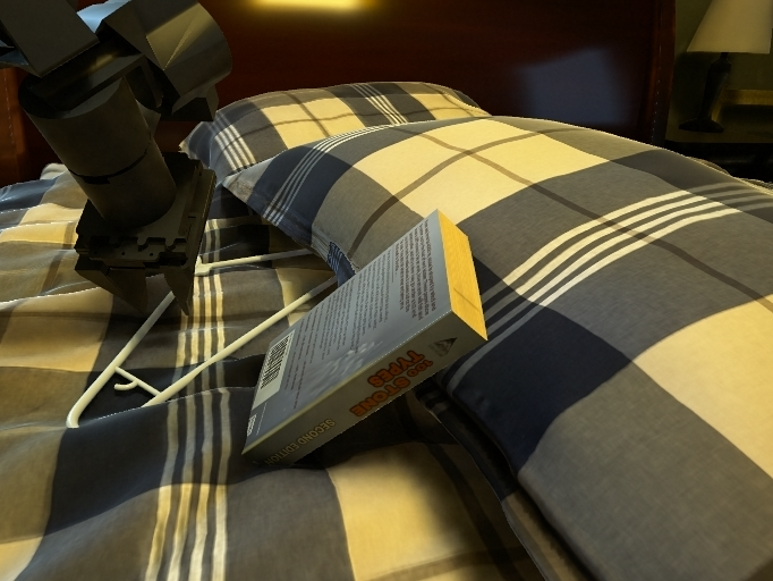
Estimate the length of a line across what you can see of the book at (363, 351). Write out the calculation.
Physical size ≈ 17.4 cm
Edge pixels: (242, 450), (473, 264)
Size in pixels = √((473 - 242)² + (450 - 264)²) = 297 px
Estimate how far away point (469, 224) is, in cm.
33.3
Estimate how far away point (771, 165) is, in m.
1.446
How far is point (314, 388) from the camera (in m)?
0.275
